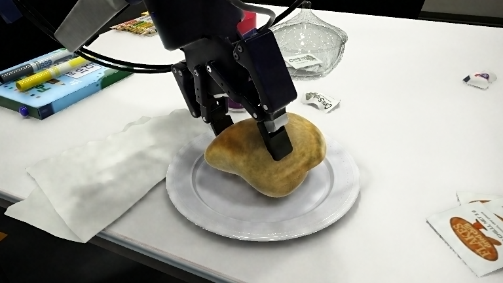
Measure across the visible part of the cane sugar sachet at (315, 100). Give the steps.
True span ~ 4.8 cm
Edges: (301, 95), (333, 107)
Apparent span = sqrt((333 - 301)**2 + (107 - 95)**2) = 34 px
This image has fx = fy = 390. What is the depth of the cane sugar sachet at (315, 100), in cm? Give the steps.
Distance = focal length * true span / apparent span = 390 * 4.8 / 34 = 55.1 cm
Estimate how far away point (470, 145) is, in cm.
43.7
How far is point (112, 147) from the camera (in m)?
0.438
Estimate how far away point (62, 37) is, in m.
0.309
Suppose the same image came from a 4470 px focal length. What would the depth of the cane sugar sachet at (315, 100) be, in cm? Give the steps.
Distance = focal length * true span / apparent span = 4470 * 4.8 / 34 = 631.1 cm
